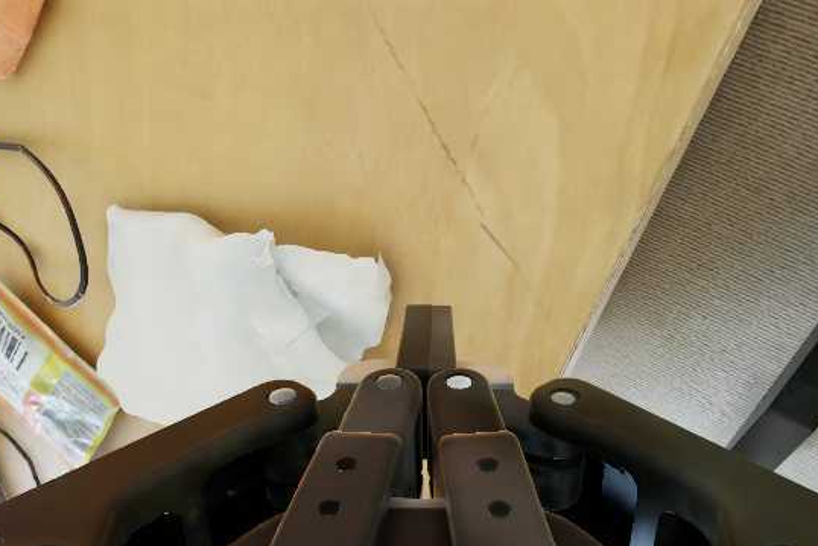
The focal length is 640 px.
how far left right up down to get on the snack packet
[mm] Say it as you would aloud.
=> Two hundred eighty millimetres to the left and one hundred thirty-eight millimetres down.
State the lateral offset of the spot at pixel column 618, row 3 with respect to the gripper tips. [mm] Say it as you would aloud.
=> Fifty-eight millimetres to the right.
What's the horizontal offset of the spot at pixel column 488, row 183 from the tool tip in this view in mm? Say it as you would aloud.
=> Twenty-one millimetres to the right.
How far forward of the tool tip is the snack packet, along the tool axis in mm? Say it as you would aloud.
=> Two hundred thirty-one millimetres.
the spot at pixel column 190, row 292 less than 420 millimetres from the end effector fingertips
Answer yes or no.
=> Yes.
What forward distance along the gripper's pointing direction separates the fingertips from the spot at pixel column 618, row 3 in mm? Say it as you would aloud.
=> Seventy-two millimetres.
